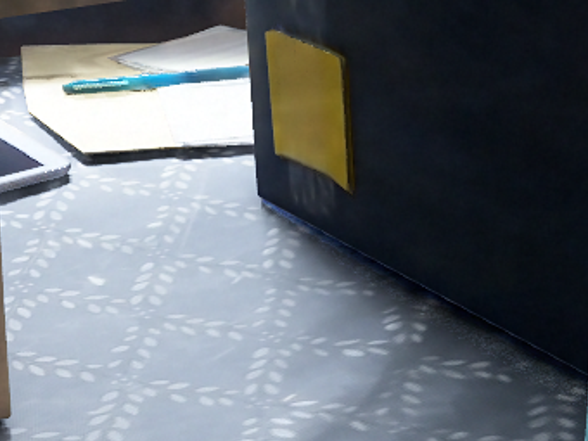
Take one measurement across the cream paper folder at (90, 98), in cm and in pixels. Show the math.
Physical span ~ 9.1 cm
Edges: (26, 100), (158, 97)
Apparent span = sqrt((158 - 26)**2 + (100 - 97)**2) = 132 px
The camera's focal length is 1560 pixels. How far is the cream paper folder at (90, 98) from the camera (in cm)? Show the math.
Depth = focal length * physical span / apparent span = 1560 * 9.1 / 132 = 107.5 cm
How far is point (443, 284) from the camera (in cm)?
83.3
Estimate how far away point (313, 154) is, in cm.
88.7
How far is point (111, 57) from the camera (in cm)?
116.8
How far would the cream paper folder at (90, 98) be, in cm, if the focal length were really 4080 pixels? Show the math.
Depth = focal length * physical span / apparent span = 4080 * 9.1 / 132 = 281.3 cm
